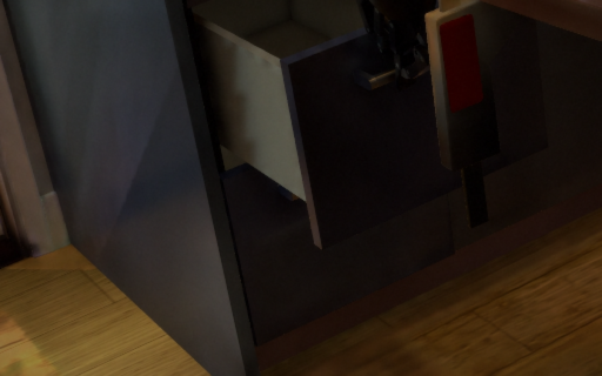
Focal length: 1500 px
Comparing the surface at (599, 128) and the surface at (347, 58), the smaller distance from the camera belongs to the surface at (347, 58).
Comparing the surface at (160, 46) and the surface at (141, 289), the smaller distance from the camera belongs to the surface at (160, 46).
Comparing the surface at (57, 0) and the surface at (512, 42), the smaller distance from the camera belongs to the surface at (512, 42).
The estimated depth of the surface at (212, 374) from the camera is 2.04 m.
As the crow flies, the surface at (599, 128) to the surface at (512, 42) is 0.48 m.
